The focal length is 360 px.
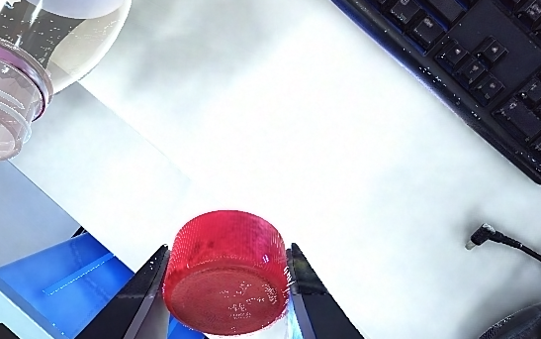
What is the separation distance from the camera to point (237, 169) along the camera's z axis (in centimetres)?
31.5

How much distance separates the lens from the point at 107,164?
375 millimetres

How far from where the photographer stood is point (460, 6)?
0.28 meters

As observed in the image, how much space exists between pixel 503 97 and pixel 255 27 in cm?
20.8

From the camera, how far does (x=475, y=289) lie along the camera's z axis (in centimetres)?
31.5

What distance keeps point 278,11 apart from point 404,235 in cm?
22.1

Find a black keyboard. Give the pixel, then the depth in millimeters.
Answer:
(521, 37), 279 millimeters

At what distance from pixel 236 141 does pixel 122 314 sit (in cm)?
24.4

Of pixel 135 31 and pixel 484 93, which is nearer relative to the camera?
pixel 484 93

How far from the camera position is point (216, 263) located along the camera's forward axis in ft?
0.26

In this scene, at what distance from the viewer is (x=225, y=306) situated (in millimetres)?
87

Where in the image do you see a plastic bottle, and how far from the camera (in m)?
(27,34), 0.102 m

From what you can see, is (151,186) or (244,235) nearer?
(244,235)

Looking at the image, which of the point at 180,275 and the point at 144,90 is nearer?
the point at 180,275

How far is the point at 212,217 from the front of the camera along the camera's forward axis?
0.09 m

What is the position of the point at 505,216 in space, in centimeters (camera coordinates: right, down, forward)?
(20.1, 4.1, 31.2)

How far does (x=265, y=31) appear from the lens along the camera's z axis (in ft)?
1.01

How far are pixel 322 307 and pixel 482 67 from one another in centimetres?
27.6

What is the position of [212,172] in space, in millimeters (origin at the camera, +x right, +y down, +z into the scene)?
(-53, 4, 315)
